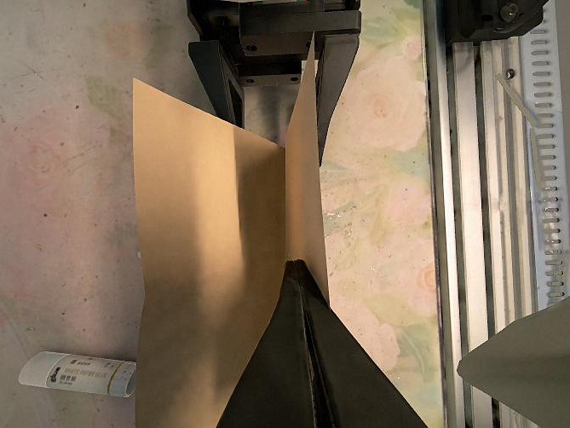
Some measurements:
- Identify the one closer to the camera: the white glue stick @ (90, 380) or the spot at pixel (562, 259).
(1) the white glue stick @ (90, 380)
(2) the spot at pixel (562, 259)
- 1
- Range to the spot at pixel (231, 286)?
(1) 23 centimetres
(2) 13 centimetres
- 2
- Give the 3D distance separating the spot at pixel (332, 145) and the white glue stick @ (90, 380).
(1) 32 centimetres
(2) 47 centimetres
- 1
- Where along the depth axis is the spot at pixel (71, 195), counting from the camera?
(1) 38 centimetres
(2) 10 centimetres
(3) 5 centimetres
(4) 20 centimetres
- 4
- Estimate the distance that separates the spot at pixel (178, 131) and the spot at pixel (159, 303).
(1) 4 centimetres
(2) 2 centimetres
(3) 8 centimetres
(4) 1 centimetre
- 3
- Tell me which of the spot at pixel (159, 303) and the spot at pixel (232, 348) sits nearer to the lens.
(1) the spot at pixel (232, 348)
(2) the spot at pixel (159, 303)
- 2
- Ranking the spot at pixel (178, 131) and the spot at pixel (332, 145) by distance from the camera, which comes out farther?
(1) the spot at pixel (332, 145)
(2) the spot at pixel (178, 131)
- 1
